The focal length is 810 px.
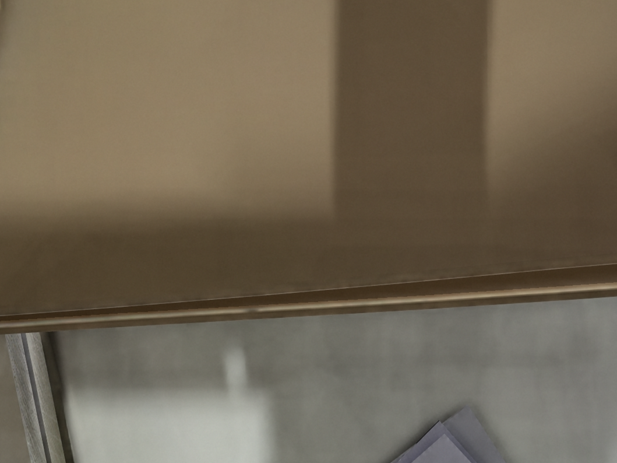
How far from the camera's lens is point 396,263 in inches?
3.13

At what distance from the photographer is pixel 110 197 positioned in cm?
7.6

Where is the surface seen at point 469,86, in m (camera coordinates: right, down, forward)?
(0.015, -0.014, 0.078)

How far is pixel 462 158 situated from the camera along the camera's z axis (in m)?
0.079

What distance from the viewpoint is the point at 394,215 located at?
0.258ft

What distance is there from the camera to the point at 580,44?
0.078 meters

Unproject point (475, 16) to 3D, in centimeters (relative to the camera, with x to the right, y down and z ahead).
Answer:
(1.6, -2.0, 7.7)

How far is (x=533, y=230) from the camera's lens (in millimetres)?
80

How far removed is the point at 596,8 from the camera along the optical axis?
0.256 feet

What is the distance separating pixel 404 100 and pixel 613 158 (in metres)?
0.022

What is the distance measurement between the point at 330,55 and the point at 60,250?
0.032m

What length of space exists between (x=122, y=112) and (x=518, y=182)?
39 mm

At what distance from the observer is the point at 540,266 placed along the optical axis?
8.1cm

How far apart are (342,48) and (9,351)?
8.3 cm

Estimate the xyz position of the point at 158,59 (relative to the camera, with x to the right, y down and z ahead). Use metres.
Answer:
(-0.014, -0.016, 0.075)

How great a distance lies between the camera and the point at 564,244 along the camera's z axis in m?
0.081

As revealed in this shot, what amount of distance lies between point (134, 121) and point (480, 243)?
35 mm
